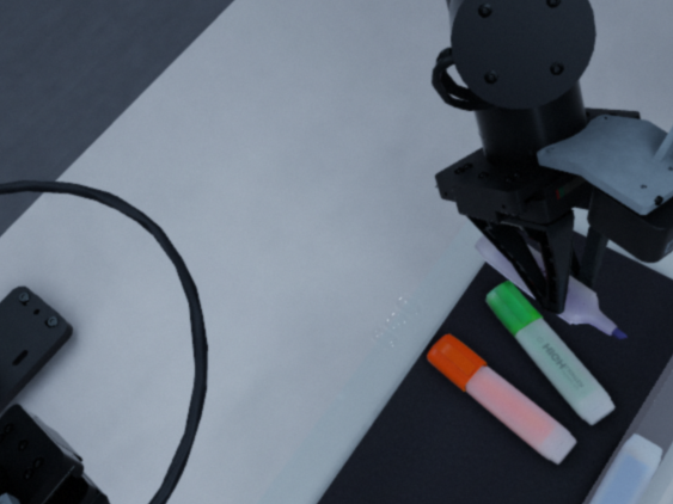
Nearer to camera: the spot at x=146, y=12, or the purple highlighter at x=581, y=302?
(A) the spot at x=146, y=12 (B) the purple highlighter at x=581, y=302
(B) the purple highlighter at x=581, y=302
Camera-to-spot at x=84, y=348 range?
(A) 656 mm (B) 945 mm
(A) 656 mm
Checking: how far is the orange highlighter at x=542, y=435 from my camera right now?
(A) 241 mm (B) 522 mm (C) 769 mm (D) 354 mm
(B) 522 mm
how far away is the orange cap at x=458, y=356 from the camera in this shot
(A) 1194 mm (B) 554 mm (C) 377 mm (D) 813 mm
(B) 554 mm
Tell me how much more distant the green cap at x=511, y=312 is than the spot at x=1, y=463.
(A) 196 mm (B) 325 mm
(A) 196 mm
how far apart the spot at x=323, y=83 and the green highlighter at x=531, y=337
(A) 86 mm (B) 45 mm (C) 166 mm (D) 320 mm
(D) 320 mm
